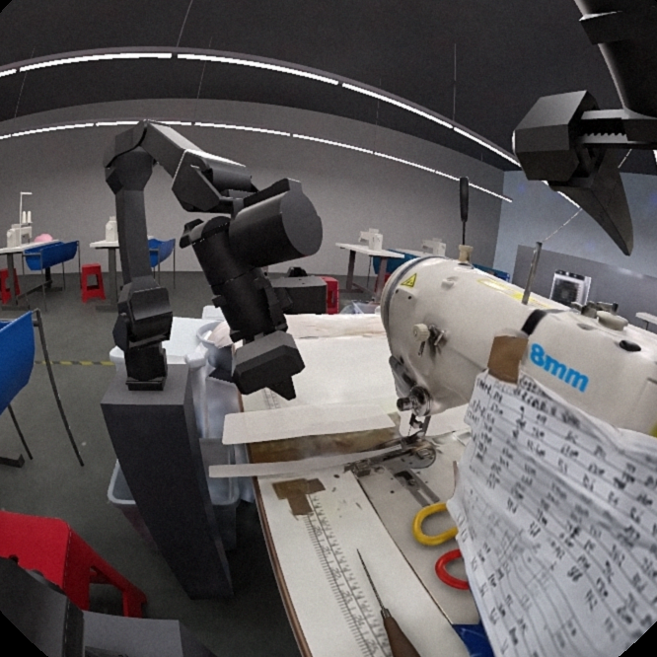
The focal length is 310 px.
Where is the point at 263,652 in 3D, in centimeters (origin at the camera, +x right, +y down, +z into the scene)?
(-18.3, 91.0, 50.8)

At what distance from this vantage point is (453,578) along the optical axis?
0.632 ft

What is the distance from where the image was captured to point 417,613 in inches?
6.63

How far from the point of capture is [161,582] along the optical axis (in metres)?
0.654

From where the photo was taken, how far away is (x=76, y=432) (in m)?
1.185

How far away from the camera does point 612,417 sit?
4.20 inches

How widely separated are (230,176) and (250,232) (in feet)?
0.272

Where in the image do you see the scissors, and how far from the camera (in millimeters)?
(429, 509), 274 millimeters

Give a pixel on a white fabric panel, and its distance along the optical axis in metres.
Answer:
(246, 433), 0.381 metres

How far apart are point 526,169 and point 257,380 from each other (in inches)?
9.53

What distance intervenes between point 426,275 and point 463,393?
122mm

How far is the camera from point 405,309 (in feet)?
0.972

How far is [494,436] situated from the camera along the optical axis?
177 millimetres

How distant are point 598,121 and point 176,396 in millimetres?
554

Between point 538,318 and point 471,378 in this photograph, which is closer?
point 538,318

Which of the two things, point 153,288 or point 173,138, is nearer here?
point 173,138

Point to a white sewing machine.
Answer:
(421,299)

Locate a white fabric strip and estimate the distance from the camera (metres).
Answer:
[275,470], 0.325 metres

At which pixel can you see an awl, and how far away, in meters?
(405, 651), 0.126 meters

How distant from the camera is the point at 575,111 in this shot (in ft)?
0.282

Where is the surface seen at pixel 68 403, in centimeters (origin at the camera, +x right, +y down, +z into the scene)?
(-157.2, 48.2, 137.0)

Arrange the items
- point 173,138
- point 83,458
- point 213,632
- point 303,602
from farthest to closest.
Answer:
1. point 83,458
2. point 213,632
3. point 173,138
4. point 303,602
